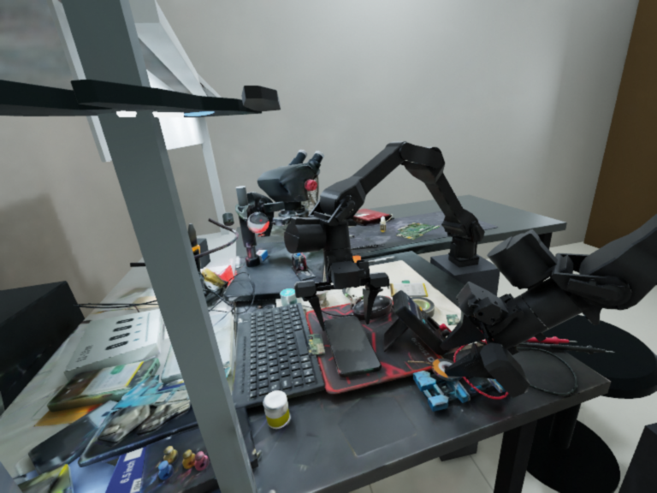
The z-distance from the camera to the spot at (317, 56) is 1868 mm.
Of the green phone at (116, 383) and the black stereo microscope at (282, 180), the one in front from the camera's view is the green phone.
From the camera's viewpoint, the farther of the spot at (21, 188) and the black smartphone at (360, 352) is the spot at (21, 188).
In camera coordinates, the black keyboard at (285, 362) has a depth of 561 mm.
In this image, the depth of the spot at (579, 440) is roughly 1123 mm.
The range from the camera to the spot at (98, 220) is 1530 mm.
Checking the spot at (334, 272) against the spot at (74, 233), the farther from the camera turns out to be the spot at (74, 233).
